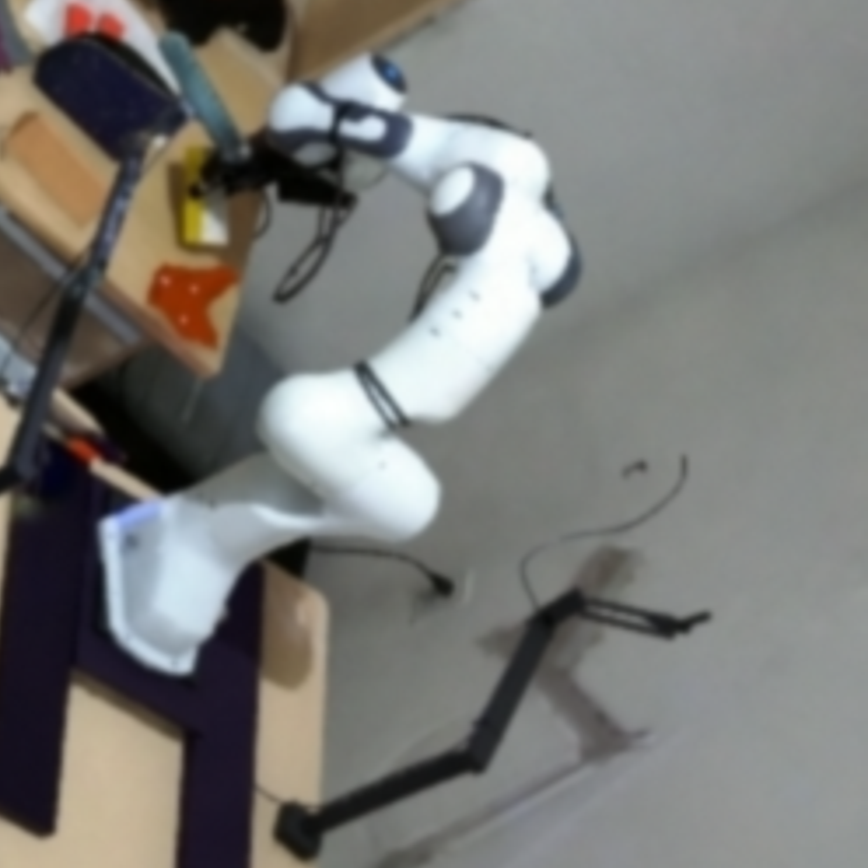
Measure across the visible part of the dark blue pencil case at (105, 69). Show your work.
True size: about 12.8 cm
Endpoints: (63, 112), (129, 45)
Size in pixels = sqrt((129 - 63)^2 + (112 - 45)^2) = 94 px
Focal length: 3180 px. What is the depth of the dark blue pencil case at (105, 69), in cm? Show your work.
Depth = focal length * true size / size in pixels = 3180 * 12.8 / 94 = 433.0 cm
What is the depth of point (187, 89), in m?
3.711
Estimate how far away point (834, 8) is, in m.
4.684
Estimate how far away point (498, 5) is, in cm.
483.4
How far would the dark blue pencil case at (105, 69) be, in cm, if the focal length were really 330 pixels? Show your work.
Depth = focal length * true size / size in pixels = 330 * 12.8 / 94 = 44.9 cm
